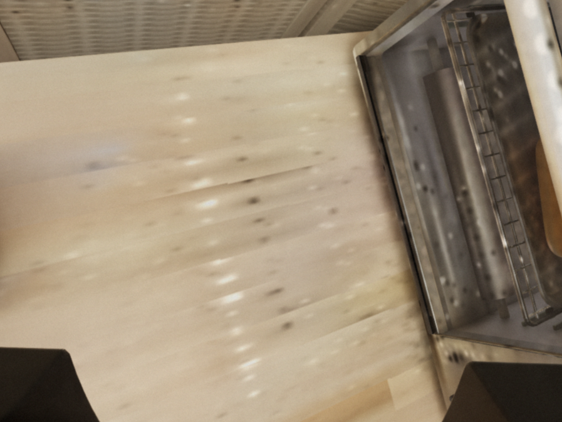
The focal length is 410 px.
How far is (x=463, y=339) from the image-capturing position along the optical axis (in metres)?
0.371

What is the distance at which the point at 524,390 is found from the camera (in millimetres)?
42

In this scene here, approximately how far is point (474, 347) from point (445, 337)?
0.033 metres

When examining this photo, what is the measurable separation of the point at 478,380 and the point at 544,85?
0.245 metres

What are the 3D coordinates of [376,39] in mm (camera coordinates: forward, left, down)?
(392, -91, -164)

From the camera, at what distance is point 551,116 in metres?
0.233

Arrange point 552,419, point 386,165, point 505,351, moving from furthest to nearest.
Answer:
point 386,165 → point 505,351 → point 552,419

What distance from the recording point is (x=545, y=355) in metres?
0.309

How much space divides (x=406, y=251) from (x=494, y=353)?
0.120 m

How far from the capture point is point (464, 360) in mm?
380

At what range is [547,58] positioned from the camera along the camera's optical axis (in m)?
0.231

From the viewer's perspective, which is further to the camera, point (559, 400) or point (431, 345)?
point (431, 345)

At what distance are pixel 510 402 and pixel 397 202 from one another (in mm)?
377

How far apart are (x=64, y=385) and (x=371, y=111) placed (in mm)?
399

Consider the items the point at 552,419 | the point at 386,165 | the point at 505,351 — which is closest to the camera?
the point at 552,419

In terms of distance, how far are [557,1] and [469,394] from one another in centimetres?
29.7

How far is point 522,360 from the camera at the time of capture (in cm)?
32.7

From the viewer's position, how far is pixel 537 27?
232mm

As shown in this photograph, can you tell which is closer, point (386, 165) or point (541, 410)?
point (541, 410)

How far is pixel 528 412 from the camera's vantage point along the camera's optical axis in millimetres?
40

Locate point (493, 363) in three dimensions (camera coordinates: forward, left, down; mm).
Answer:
(46, -24, 17)

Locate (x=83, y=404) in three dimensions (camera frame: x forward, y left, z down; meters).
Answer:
(0.052, 0.025, 0.025)
